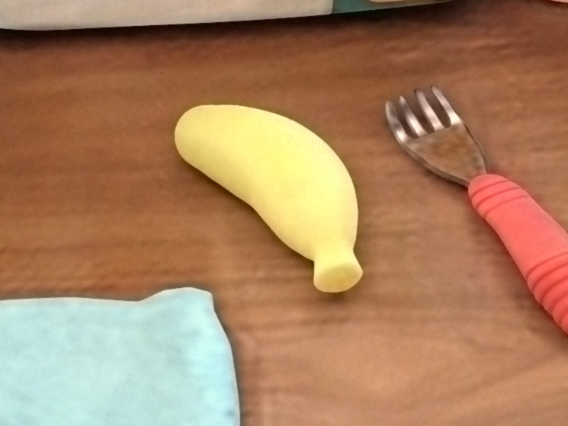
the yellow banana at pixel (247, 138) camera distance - 73.0 cm.
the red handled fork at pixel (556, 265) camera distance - 70.2 cm.
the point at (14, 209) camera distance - 74.1 cm.
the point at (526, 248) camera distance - 71.1 cm.
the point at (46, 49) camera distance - 80.5 cm.
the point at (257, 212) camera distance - 72.8 cm.
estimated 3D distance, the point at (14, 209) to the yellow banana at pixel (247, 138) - 8.6 cm.
